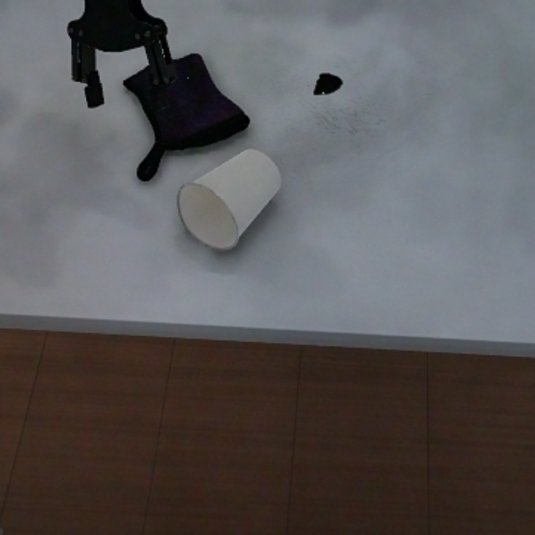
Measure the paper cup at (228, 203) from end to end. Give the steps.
Actual span ≈ 10.3 cm
Endpoints: (186, 228), (280, 174)
Span in the image = sqrt((280 - 186)^2 + (228 - 174)^2) = 108 px
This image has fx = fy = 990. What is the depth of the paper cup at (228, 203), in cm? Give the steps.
Distance = focal length * actual span / span in the image = 990 * 10.3 / 108 = 94.4 cm
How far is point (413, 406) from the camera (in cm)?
168.1
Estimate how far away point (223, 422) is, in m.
1.645
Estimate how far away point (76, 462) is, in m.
1.591
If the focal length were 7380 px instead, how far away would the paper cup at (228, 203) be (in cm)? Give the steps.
Distance = focal length * actual span / span in the image = 7380 * 10.3 / 108 = 703.8 cm
